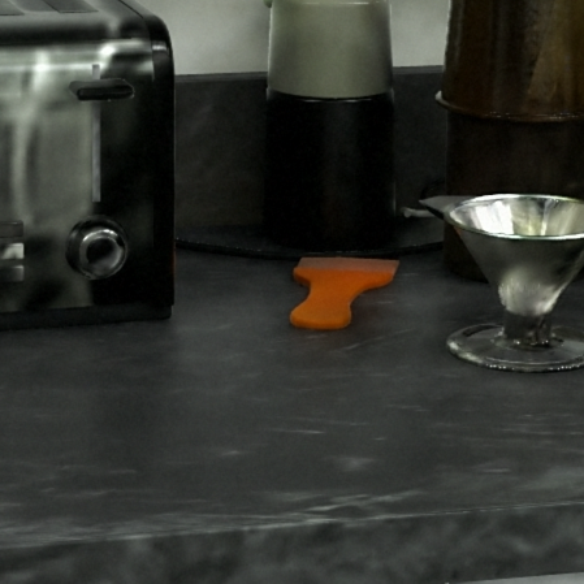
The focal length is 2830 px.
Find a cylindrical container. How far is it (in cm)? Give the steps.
Location: (308, 74)
Opposite edges: (266, 116), (393, 116)
Apparent span = 393 − 266 = 127 px
Physical span ≈ 8.7 cm
Depth = focal length × physical span ÷ apparent span = 2830 × 8.7 ÷ 127 = 193.9 cm
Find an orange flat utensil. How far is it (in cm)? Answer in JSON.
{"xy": [342, 278], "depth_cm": 184.3}
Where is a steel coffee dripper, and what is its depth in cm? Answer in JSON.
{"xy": [533, 258], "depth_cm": 165.9}
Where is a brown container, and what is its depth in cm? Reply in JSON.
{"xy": [523, 48], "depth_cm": 180.8}
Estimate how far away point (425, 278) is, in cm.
186.8
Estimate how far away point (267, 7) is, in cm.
199.0
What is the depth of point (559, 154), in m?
1.829
